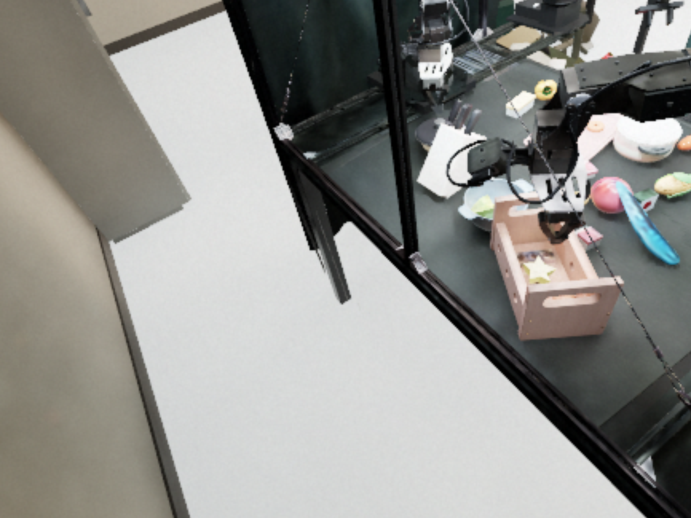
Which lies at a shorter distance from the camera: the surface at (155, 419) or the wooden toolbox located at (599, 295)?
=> wooden toolbox located at (599, 295)
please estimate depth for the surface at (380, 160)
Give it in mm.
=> 1079
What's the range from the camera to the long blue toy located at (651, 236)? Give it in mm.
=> 756
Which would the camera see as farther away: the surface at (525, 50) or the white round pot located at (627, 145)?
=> surface at (525, 50)
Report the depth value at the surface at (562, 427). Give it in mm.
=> 632
